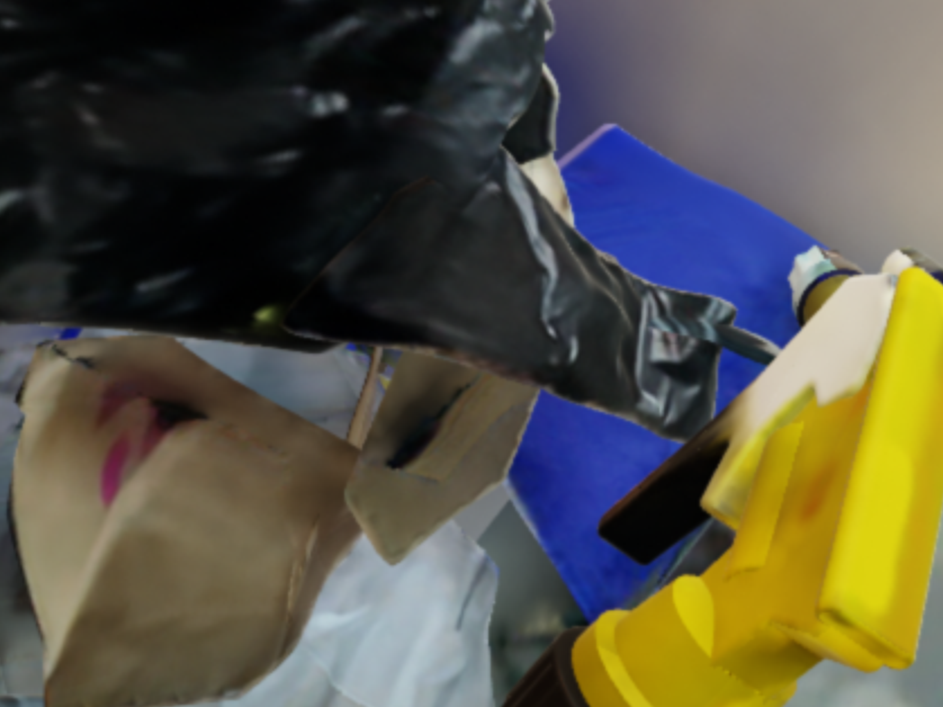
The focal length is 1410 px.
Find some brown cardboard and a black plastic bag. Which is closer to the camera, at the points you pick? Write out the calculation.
Brown cardboard: pixel (158, 482), depth ≈ 50.4 cm
Black plastic bag: pixel (255, 66), depth ≈ 36.8 cm
Comparison: 36.8 < 50.4
Closer: black plastic bag
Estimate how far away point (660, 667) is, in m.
0.197
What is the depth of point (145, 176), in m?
0.368
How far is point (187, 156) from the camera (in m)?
0.368
